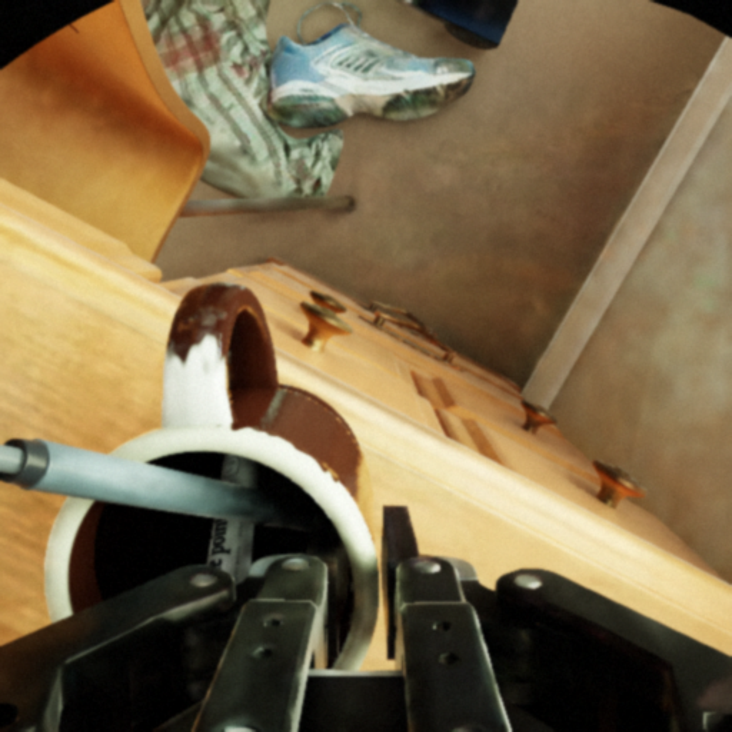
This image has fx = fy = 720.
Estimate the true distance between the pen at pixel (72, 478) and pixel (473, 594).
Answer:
around 3.1 inches
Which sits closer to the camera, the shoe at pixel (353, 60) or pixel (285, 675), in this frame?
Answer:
pixel (285, 675)
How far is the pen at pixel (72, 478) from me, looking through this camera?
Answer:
around 5.0 inches
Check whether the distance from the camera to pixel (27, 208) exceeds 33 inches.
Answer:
no
